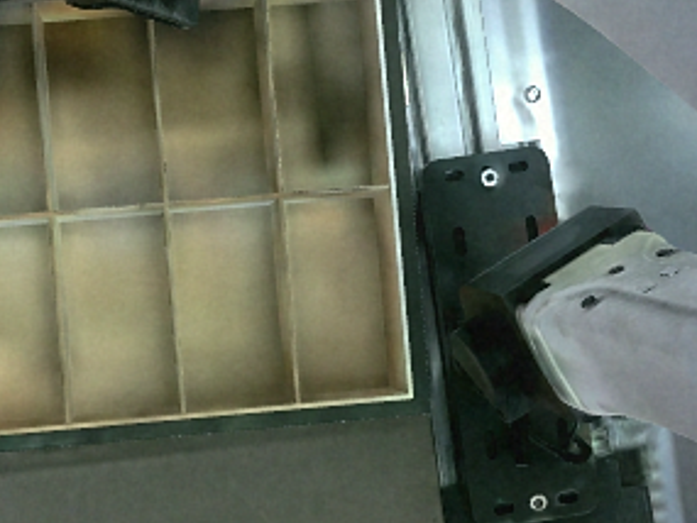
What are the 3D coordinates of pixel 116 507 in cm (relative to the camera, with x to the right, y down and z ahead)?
(-12.5, 13.3, 58.5)

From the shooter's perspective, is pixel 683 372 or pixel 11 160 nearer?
pixel 683 372

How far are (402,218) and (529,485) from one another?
163 mm

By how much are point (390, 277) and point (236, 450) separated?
0.126 meters

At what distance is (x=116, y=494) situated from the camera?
585 millimetres

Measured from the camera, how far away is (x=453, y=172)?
62.4 cm

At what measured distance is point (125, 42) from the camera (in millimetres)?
589

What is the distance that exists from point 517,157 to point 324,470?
198 mm

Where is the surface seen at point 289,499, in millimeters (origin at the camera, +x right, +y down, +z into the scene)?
(-32, 130, 603)

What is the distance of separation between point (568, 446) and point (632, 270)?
0.699ft

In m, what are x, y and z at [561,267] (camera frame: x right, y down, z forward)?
(0.085, 0.003, 0.464)

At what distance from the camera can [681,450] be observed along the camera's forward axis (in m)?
0.641

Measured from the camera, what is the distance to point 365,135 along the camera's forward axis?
2.002 ft

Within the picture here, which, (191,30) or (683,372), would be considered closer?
(683,372)

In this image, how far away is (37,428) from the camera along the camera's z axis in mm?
531

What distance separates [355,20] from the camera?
0.612m

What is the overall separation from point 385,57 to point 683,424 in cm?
25.6

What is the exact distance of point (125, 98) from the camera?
0.588 metres

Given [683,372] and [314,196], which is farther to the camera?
[314,196]

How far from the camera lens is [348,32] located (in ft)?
2.003

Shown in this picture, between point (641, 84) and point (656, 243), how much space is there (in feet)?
0.743
